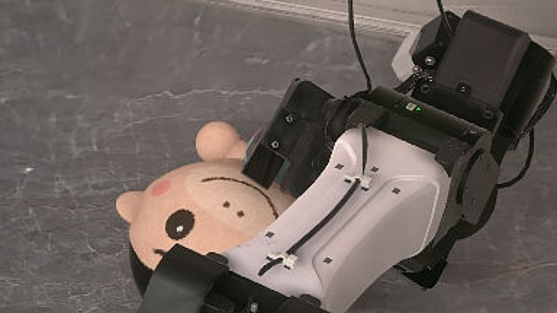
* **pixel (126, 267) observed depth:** 7 feet
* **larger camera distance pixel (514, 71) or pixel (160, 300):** pixel (514, 71)
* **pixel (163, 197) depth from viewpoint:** 6 feet
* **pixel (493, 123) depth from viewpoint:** 6 feet
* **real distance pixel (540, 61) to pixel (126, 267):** 1 foot
